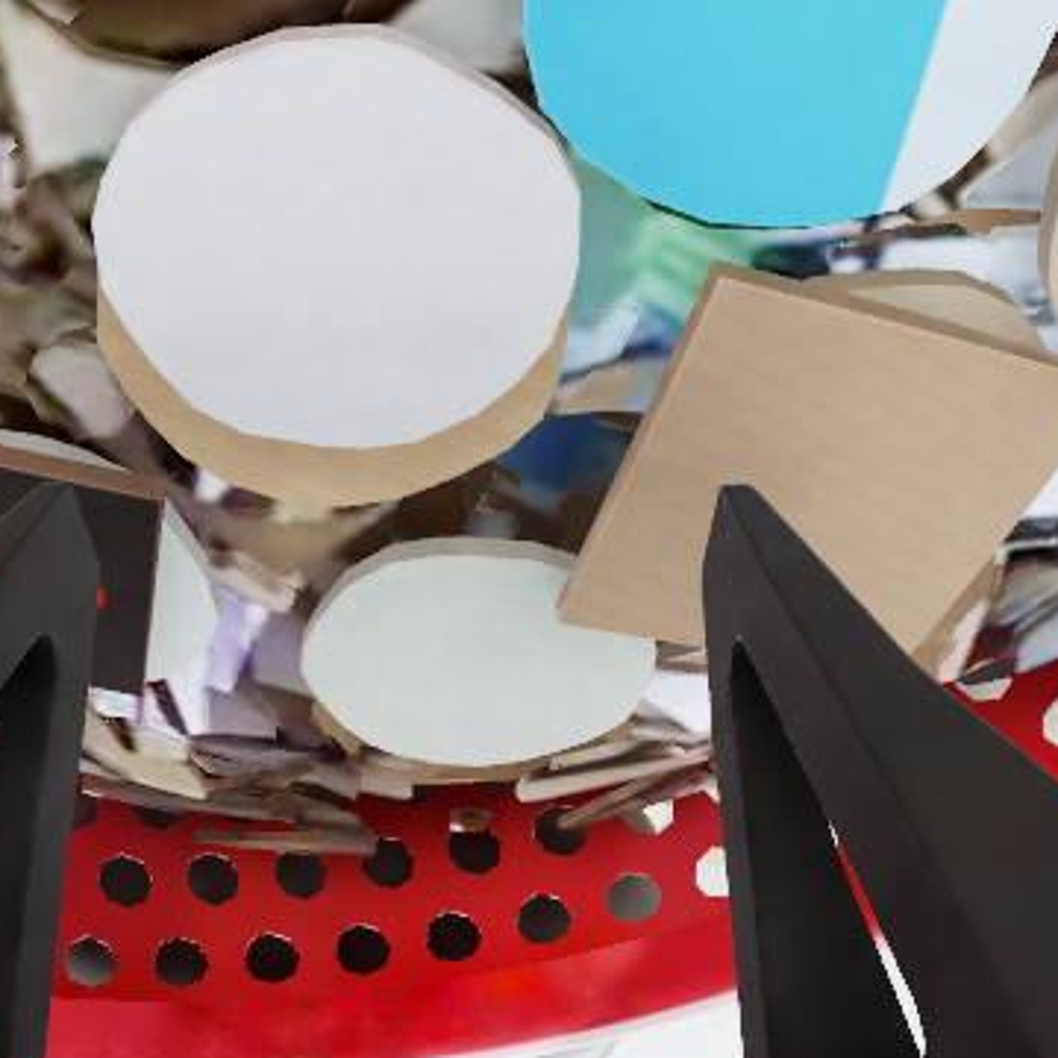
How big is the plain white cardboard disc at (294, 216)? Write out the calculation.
Actual span ≈ 5.3 cm
Edges: (125, 132), (549, 344)
Apparent span = sqrt((549 - 125)^2 + (344 - 132)^2) = 474 px
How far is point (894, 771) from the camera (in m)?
0.063
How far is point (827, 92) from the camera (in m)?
0.106
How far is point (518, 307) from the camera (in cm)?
12.5
